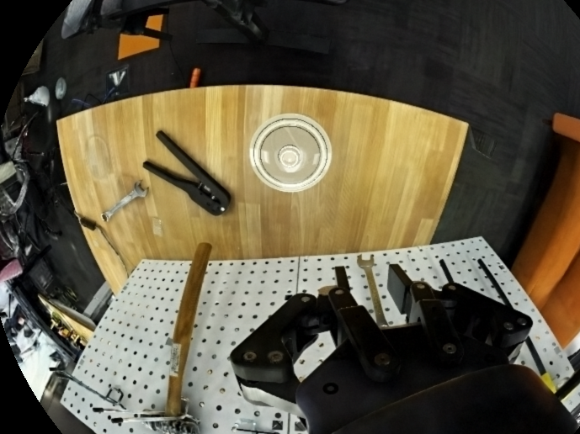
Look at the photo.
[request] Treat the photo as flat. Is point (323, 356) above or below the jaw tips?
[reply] Below
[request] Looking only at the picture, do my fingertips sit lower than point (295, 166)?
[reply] Yes
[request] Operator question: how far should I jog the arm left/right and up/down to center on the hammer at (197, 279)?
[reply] 0.221 m left and 0.074 m down
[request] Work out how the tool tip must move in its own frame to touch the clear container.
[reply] 0.071 m left, 0.107 m up and 0.090 m forward
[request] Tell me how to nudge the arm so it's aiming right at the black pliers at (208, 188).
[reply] 0.226 m left and 0.056 m up
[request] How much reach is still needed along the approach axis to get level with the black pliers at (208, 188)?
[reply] 0.203 m
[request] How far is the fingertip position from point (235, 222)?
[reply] 0.305 m
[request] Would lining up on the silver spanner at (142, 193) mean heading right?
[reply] No
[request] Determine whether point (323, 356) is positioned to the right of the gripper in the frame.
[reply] No
